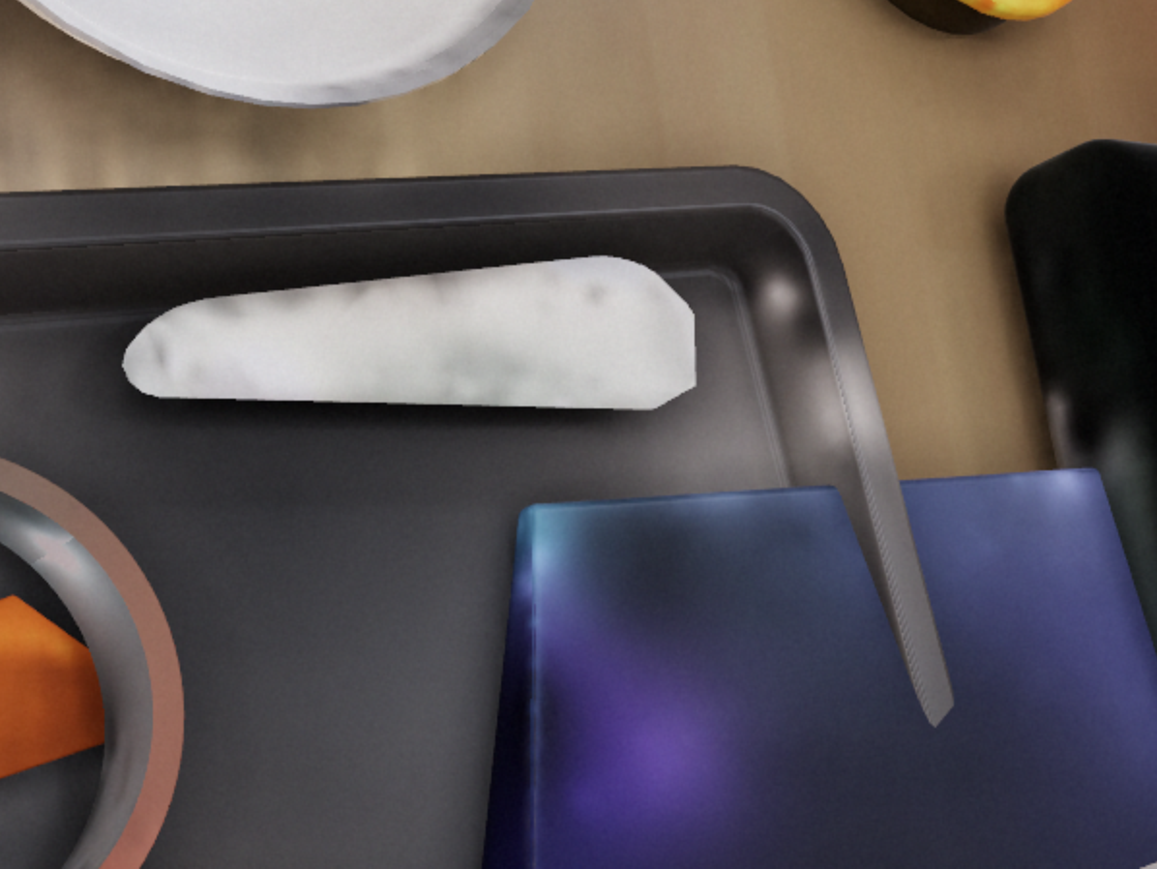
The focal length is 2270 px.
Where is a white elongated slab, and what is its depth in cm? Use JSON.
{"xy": [474, 326], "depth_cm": 45.8}
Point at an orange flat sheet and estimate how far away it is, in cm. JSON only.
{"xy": [0, 722], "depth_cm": 39.5}
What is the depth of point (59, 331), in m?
0.43
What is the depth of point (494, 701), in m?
0.46
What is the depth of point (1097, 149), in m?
0.57
